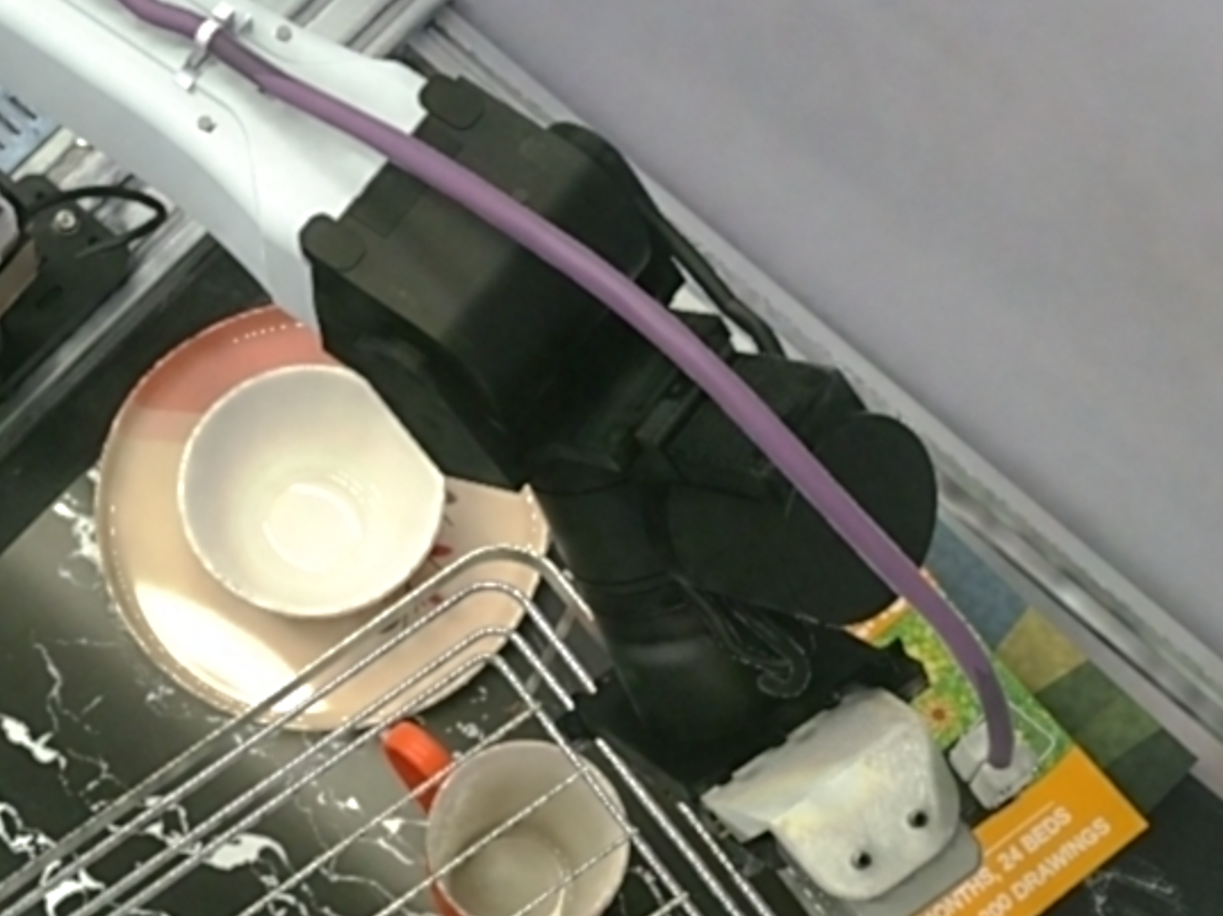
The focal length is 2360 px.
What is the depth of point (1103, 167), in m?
0.910
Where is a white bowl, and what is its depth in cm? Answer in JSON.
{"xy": [340, 463], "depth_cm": 108.9}
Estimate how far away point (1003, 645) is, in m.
1.053
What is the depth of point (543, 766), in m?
0.989
